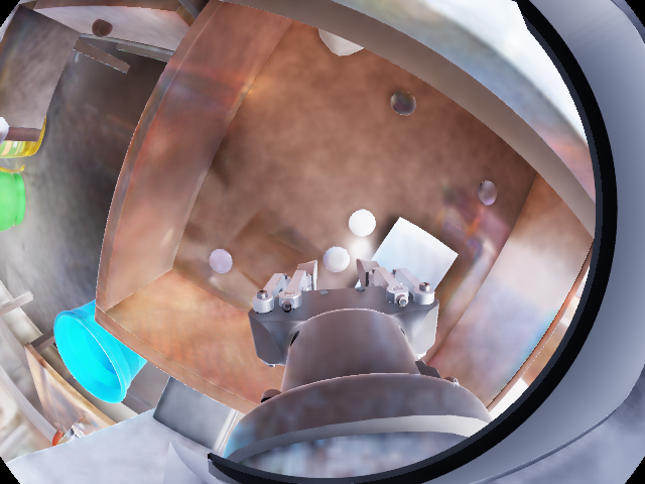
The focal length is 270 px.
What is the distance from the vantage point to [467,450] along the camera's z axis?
1.1 cm

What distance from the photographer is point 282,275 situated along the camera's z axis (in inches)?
6.00

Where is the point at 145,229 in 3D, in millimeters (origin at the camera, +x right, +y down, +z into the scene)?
(-135, -10, 173)

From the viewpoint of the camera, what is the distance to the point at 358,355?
2.59 inches

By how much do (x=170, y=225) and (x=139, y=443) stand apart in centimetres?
26.5

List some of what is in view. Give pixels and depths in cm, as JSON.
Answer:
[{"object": "small white disc", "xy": [333, 259], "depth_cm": 24.9}]

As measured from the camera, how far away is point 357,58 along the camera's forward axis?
0.210 m

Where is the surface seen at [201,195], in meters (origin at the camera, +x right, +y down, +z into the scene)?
(-0.119, -0.046, 0.240)

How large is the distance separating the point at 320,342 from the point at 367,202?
0.594 feet

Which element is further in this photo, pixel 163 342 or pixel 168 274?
pixel 168 274

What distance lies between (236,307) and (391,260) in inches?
6.46

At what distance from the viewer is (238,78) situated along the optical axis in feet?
0.613

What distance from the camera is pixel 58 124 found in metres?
0.694

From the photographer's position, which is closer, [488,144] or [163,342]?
[163,342]

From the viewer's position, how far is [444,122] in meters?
0.221

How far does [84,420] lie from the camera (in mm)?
520

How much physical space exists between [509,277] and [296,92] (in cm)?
27.3
